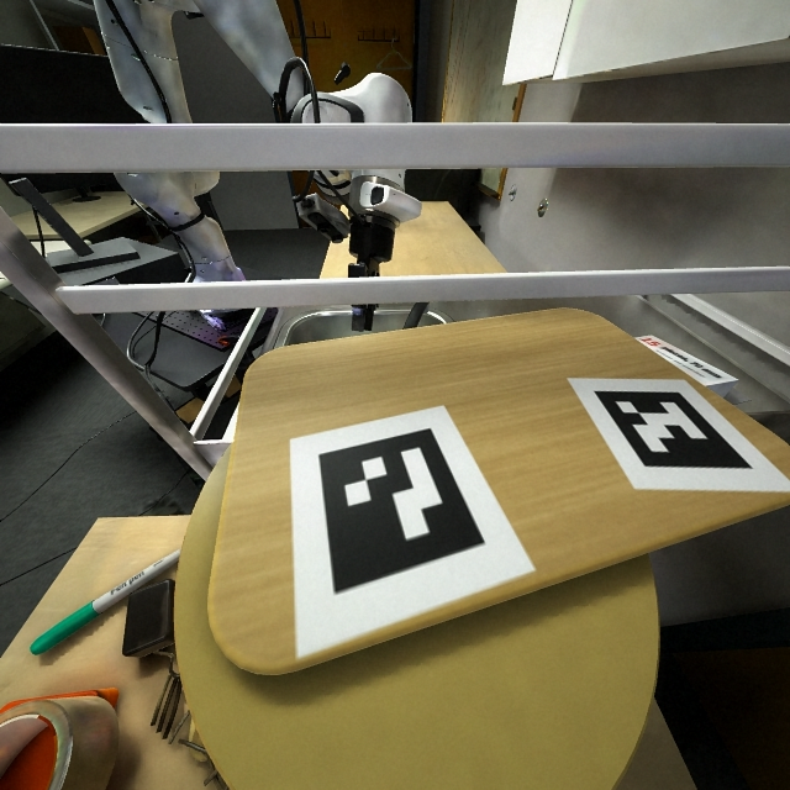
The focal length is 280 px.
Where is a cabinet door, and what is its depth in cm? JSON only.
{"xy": [538, 37], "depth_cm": 82.0}
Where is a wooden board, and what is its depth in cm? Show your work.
Position in the image: (433, 421)
Endpoints: (429, 325), (519, 596)
Span in pixels = √((519 - 429)² + (596 - 325)²) = 286 px
Physical span ≈ 14.6 cm
Distance from the camera = focal length × physical span / span in pixels = 280 × 14.6 / 286 = 14.3 cm
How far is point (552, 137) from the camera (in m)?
0.185
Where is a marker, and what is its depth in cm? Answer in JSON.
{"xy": [108, 601], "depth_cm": 30.7}
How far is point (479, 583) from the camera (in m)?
0.087
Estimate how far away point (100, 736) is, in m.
0.219
